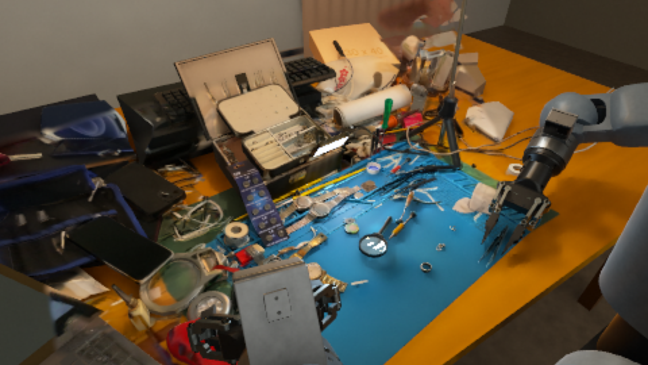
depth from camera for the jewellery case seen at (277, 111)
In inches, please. 32 inches
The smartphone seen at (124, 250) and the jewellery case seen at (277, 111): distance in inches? 15 inches
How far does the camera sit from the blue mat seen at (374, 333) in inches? 22 inches
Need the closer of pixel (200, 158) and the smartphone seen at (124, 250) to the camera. the smartphone seen at (124, 250)
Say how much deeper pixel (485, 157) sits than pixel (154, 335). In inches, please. 13 inches
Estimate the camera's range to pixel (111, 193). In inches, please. 29 inches
